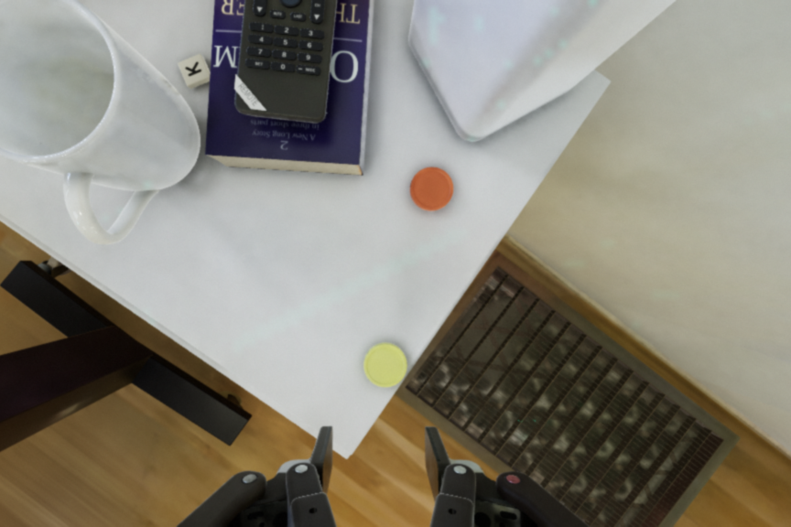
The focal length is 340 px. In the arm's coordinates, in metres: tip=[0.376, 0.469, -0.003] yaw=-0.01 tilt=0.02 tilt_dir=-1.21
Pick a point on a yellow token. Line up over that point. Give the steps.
Yellow token: pixel (386, 355)
Where the gripper would land: (376, 386)
Offset right in the picture ≈ 0.008 m
Offset up in the picture ≈ 0.025 m
Picture right, in the arm's axes = (cos(yaw), sin(yaw)) = (cos(-0.01), sin(-0.01)) = (1.000, -0.010)
Picture up, in the arm's axes = (-sin(yaw), cos(yaw)) = (0.010, 1.000)
Move = offset right · picture right + offset up · picture up = 0.008 · (1.000, -0.010) + 0.025 · (0.010, 1.000) = (0.008, 0.025) m
Target = tip + move = (0.376, 0.469) + (0.008, 0.025) = (0.384, 0.494) m
Length of the move = √(0.008² + 0.025²) = 0.026 m
Lined up before moving (within 0.02 m)? 0.026 ≥ 0.02, so no
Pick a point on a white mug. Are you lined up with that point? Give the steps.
White mug: pixel (53, 121)
Where the gripper would land: (376, 386)
Offset right in the picture ≈ -0.201 m
Offset up in the picture ≈ 0.183 m
Picture right, in the arm's axes = (cos(yaw), sin(yaw)) = (cos(-0.01), sin(-0.01)) = (1.000, -0.010)
Picture up, in the arm's axes = (-sin(yaw), cos(yaw)) = (0.010, 1.000)
Move = offset right · picture right + offset up · picture up = -0.201 · (1.000, -0.010) + 0.183 · (0.010, 1.000) = (-0.199, 0.185) m
Target = tip + move = (0.376, 0.469) + (-0.199, 0.185) = (0.177, 0.654) m
Length of the move = √((-0.199)² + 0.185²) = 0.272 m
Lined up (within 0.02 m)? 0.272 ≥ 0.02, so no
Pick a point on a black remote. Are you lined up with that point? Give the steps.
Black remote: pixel (290, 63)
Where the gripper would land: (376, 386)
Offset right in the picture ≈ -0.052 m
Offset up in the picture ≈ 0.216 m
Picture right, in the arm's axes = (cos(yaw), sin(yaw)) = (cos(-0.01), sin(-0.01)) = (1.000, -0.010)
Picture up, in the arm's axes = (-sin(yaw), cos(yaw)) = (0.010, 1.000)
Move = offset right · picture right + offset up · picture up = -0.052 · (1.000, -0.010) + 0.216 · (0.010, 1.000) = (-0.050, 0.217) m
Target = tip + move = (0.376, 0.469) + (-0.050, 0.217) = (0.326, 0.686) m
Length of the move = √((-0.050)² + 0.217²) = 0.223 m
Lined up (within 0.02 m)? 0.223 ≥ 0.02, so no
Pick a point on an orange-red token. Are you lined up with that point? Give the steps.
Orange-red token: pixel (436, 196)
Where the gripper would land: (376, 386)
Offset right in the picture ≈ 0.046 m
Offset up in the picture ≈ 0.145 m
Picture right, in the arm's axes = (cos(yaw), sin(yaw)) = (cos(-0.01), sin(-0.01)) = (1.000, -0.010)
Picture up, in the arm's axes = (-sin(yaw), cos(yaw)) = (0.010, 1.000)
Move = offset right · picture right + offset up · picture up = 0.046 · (1.000, -0.010) + 0.145 · (0.010, 1.000) = (0.047, 0.145) m
Target = tip + move = (0.376, 0.469) + (0.047, 0.145) = (0.423, 0.614) m
Length of the move = √(0.047² + 0.145²) = 0.152 m
Lined up (within 0.02 m)? 0.152 ≥ 0.02, so no
